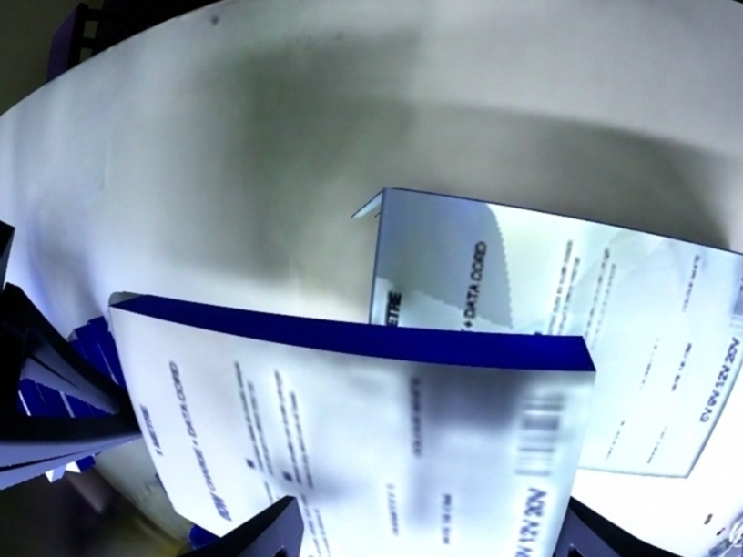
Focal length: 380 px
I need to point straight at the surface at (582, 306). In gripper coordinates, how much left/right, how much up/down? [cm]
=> Right 5.3 cm and up 4.8 cm
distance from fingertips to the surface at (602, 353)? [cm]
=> 8.2 cm
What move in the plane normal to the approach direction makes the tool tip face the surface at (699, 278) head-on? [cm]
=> Right 9.6 cm and up 5.9 cm
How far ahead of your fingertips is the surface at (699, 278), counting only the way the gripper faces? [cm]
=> 3.3 cm
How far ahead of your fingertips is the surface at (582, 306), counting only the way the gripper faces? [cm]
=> 4.5 cm
